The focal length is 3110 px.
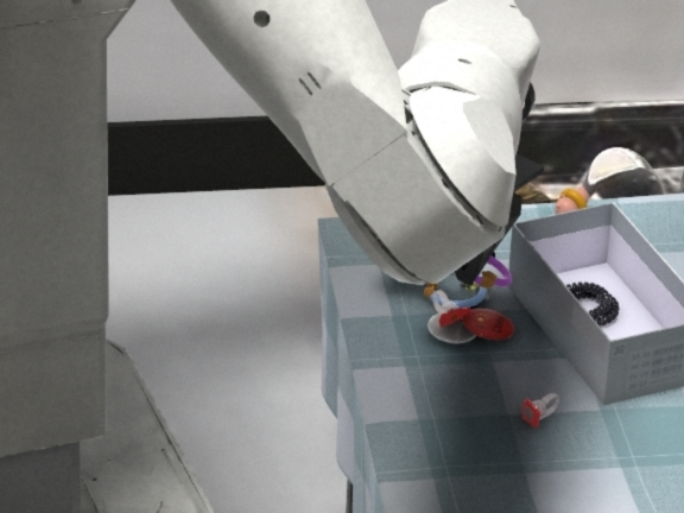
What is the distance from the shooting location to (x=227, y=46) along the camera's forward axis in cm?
199.0

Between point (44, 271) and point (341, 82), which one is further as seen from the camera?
point (44, 271)

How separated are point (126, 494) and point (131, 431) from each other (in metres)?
0.094

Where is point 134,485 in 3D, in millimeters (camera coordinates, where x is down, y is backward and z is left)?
(204, -2772, 185)

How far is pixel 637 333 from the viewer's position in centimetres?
264.3

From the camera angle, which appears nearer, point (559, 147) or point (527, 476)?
point (527, 476)

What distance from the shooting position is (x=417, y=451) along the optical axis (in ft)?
8.204

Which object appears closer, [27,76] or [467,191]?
[467,191]

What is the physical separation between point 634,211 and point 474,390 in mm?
315

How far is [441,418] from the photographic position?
2.538 m

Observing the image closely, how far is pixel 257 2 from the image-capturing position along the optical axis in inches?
77.54

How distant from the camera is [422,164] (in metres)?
1.982

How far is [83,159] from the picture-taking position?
2.433 m

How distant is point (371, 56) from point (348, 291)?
0.719 m

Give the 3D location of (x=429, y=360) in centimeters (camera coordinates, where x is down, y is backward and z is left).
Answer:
(8.7, -260.4, -7.3)

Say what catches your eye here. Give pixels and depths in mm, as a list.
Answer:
- grey open box (580, 242): 2704 mm
- red round badge (498, 325): 2635 mm
- black beaded coil (607, 303): 2651 mm
- purple bangle (487, 278): 2581 mm

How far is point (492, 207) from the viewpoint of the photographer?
2.010 m

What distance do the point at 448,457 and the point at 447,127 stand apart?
0.550m
